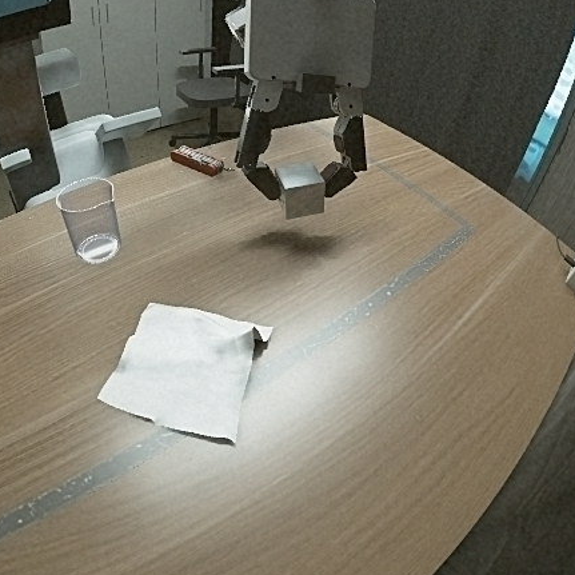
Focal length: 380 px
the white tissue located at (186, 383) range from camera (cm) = 36
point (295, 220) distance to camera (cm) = 57
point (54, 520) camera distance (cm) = 25
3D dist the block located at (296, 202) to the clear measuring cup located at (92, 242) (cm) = 26
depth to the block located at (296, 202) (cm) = 48
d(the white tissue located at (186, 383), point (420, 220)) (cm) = 47
